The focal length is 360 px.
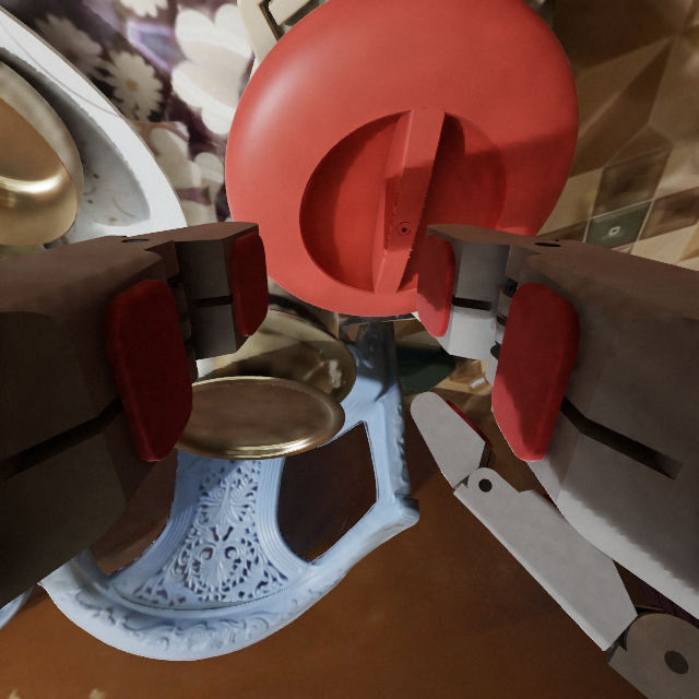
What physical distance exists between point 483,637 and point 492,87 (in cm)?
144.4

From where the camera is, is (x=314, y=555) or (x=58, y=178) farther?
(x=314, y=555)

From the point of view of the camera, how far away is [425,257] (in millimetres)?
125

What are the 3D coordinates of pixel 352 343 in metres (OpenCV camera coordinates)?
(0.005, -0.011, 0.640)

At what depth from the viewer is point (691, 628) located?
12.0 cm

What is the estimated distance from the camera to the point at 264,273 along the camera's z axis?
13.1cm

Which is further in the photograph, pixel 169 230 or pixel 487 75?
pixel 487 75

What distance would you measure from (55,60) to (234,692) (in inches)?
42.54

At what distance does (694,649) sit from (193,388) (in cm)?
25.5

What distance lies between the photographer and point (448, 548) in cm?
122.8

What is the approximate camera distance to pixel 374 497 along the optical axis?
3.910ft

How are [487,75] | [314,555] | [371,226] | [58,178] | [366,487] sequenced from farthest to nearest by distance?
[366,487] > [314,555] > [58,178] > [371,226] > [487,75]

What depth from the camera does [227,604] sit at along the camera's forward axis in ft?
2.538

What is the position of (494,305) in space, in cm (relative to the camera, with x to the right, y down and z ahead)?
(4.0, -1.2, 10.1)

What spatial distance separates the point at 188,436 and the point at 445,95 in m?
0.297

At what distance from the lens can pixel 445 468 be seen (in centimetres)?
18.2

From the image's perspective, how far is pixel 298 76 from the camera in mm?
144
